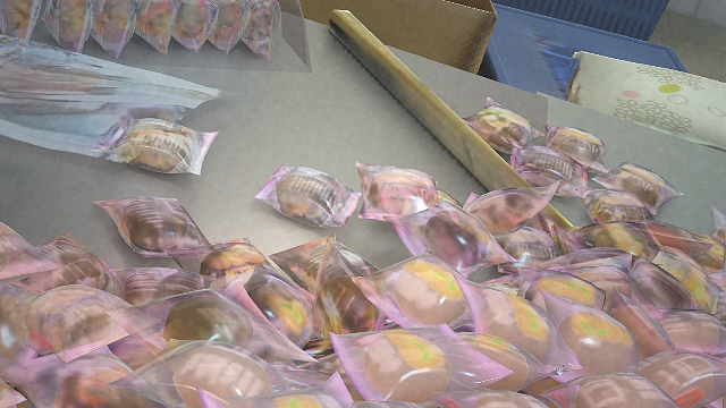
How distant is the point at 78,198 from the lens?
98.5 centimetres

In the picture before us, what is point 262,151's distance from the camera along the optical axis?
1144 mm

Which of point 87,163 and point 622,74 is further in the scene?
point 622,74

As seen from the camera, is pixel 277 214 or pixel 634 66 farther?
pixel 634 66

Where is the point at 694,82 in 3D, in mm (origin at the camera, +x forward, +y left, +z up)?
(2117, -579, 213)

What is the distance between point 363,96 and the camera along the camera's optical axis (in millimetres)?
1317

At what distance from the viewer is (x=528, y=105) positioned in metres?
1.426

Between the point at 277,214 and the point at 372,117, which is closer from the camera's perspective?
the point at 277,214

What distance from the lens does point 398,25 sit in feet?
5.534

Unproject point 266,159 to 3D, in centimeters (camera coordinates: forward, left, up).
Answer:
(113.2, 9.1, 4.2)

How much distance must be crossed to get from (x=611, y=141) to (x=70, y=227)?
27.45 inches

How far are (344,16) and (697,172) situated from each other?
44.9 centimetres

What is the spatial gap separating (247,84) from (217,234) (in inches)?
11.95

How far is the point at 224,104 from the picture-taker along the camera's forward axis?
1.206 metres

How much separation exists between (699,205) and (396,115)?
34.4cm

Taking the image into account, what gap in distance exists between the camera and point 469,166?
122.6 cm

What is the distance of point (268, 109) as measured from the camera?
4.018 feet
